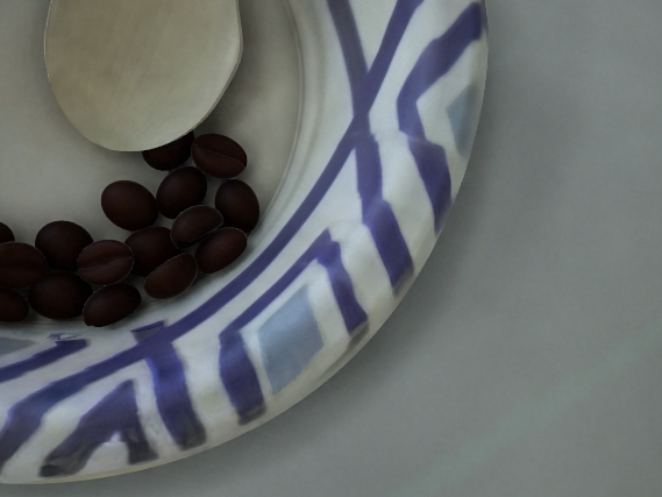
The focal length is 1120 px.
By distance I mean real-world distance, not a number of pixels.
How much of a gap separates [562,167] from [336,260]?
6.8cm

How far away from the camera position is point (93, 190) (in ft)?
0.70

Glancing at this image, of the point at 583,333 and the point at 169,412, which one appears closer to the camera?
the point at 169,412

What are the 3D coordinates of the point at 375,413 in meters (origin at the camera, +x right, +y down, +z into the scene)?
(0.009, 0.032, 0.218)

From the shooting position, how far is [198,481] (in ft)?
0.69

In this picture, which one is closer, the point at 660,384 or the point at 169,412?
the point at 169,412

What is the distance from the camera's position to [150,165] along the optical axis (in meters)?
0.21

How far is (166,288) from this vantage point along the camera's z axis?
0.673 ft

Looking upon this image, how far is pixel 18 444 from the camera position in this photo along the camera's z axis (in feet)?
0.56

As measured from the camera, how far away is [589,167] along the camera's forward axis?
0.759ft

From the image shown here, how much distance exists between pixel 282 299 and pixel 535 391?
2.54 inches

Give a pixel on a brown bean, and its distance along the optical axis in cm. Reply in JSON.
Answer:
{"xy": [215, 250], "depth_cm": 20.8}

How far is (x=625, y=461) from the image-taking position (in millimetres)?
223

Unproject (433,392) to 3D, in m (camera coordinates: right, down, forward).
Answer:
(0.020, 0.028, 0.220)

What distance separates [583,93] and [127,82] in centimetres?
9.3

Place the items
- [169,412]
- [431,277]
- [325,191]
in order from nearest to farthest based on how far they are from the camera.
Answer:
[169,412] → [325,191] → [431,277]

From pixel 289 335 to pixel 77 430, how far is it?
0.120 feet

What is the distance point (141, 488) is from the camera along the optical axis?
0.688 feet
